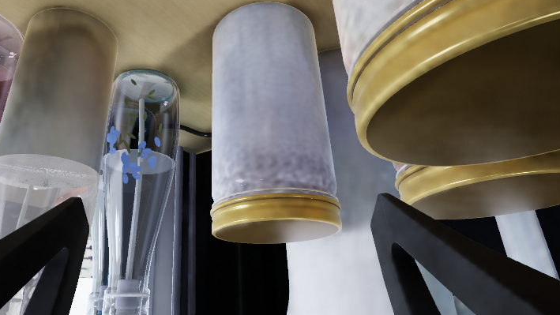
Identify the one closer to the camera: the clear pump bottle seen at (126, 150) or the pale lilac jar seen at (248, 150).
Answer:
The pale lilac jar.
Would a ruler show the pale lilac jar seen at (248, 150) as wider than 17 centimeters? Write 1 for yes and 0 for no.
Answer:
0
